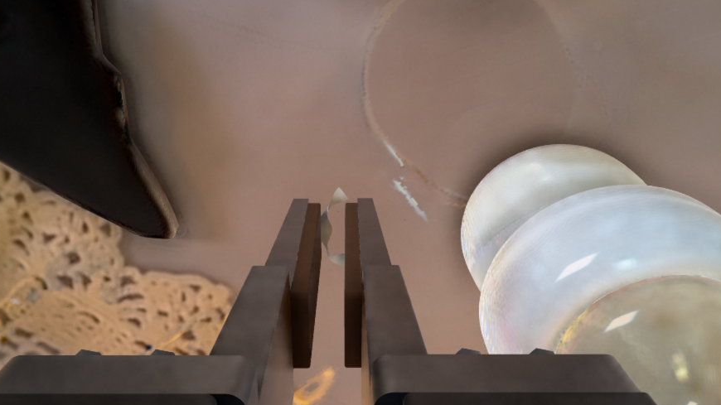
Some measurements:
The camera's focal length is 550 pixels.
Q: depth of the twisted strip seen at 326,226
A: The camera is 136 mm from the twisted strip seen at 326,226.
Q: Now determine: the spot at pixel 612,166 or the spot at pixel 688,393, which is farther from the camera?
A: The spot at pixel 612,166 is the more distant one.
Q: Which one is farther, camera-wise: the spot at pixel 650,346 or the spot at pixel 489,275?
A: The spot at pixel 489,275, by depth.
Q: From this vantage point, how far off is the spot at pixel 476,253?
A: It's about 182 mm away.
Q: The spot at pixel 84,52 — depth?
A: Close to 177 mm.
